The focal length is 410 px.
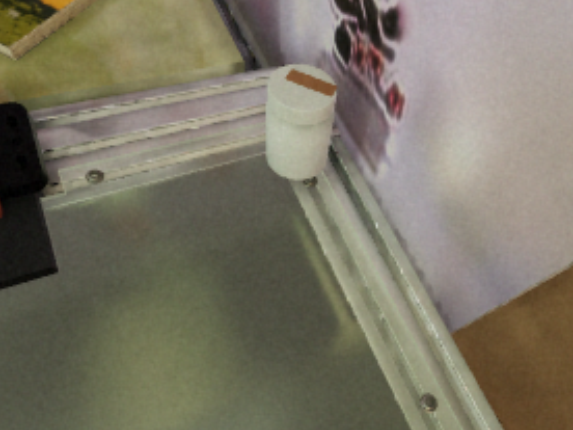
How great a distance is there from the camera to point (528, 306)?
42.3cm

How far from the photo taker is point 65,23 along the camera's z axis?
1.304ft

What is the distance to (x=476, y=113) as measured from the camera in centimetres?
21.3

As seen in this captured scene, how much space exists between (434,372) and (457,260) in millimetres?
80

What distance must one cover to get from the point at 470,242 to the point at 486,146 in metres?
0.063

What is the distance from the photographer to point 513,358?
473 millimetres

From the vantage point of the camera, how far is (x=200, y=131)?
0.353 m

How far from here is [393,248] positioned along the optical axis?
1.023 feet

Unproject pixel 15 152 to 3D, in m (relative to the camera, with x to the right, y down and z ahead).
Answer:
(-0.172, -0.037, 0.302)

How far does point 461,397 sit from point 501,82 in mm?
206

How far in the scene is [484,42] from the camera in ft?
0.647

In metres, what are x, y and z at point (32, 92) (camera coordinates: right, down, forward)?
(-0.188, -0.089, 0.356)

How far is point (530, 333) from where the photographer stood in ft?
1.421

